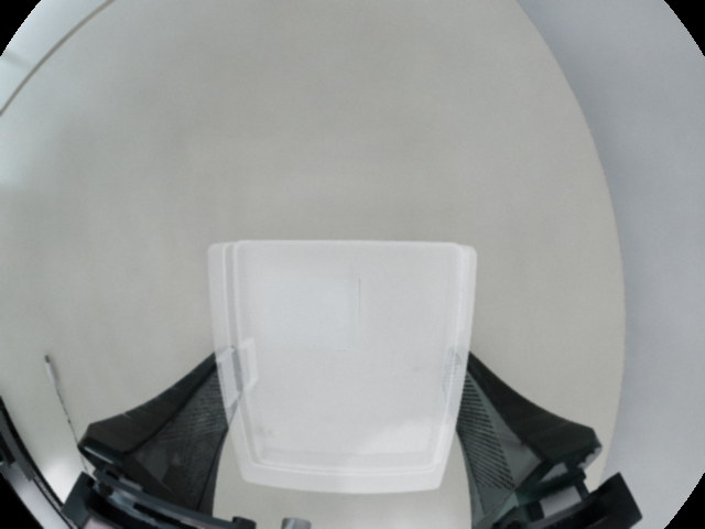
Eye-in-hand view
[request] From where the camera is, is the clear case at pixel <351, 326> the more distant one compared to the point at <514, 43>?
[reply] nope
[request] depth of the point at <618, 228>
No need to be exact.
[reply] about 13 centimetres
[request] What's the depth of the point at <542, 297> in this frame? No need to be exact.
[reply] about 13 centimetres
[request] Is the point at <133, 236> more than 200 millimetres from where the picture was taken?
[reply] nope
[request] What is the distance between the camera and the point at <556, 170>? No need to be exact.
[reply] about 13 centimetres
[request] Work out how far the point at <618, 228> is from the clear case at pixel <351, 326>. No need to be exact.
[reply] about 20 centimetres
